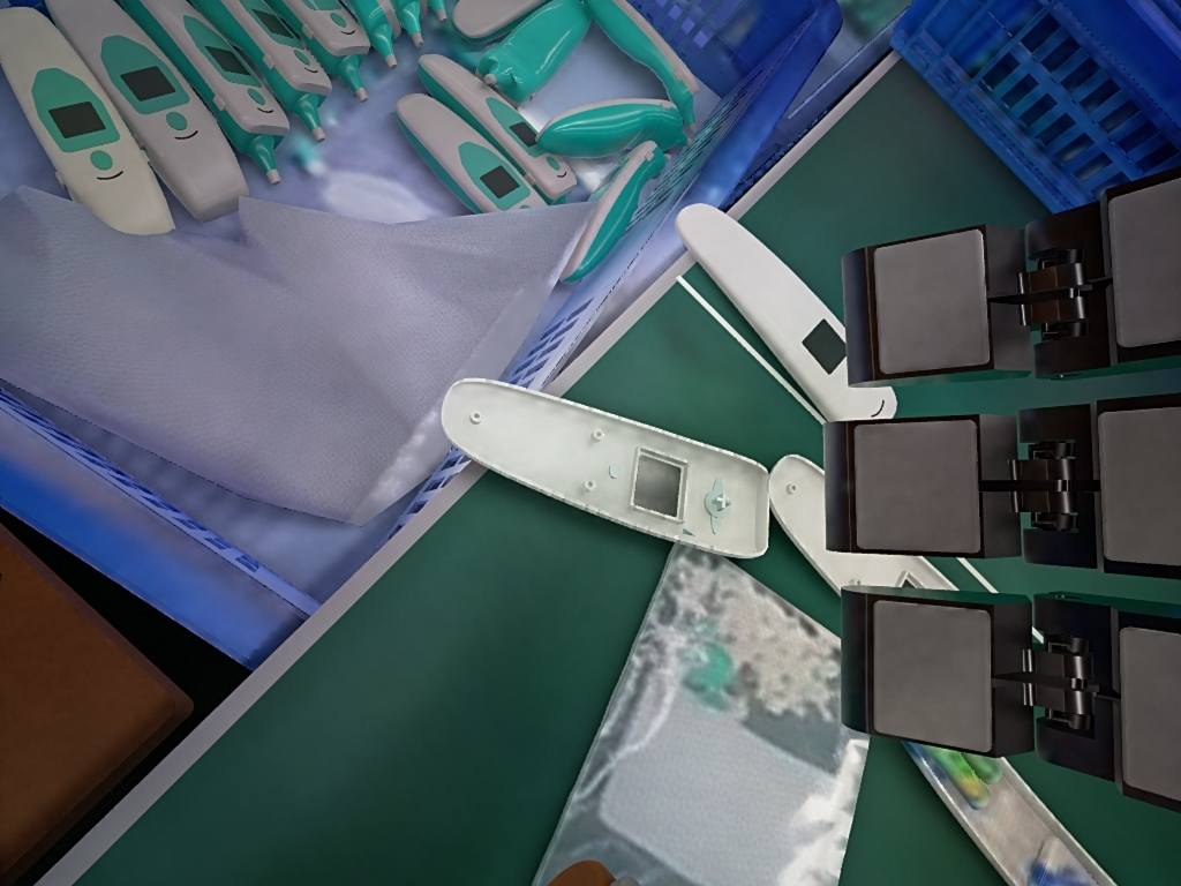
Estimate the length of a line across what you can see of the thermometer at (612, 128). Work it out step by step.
Actual span ≈ 3.7 cm
Edges: (609, 100), (615, 153)
Span in pixels = √((615 - 609)² + (153 - 100)²) = 53 px
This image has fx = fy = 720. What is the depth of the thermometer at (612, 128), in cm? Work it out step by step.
Depth = focal length × actual span / span in pixels = 720 × 3.7 / 53 = 50.3 cm
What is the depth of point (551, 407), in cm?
26.4
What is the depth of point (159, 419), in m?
0.34
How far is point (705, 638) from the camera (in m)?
0.26
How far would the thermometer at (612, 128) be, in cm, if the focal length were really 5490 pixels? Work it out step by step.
Depth = focal length × actual span / span in pixels = 5490 × 3.7 / 53 = 383.3 cm
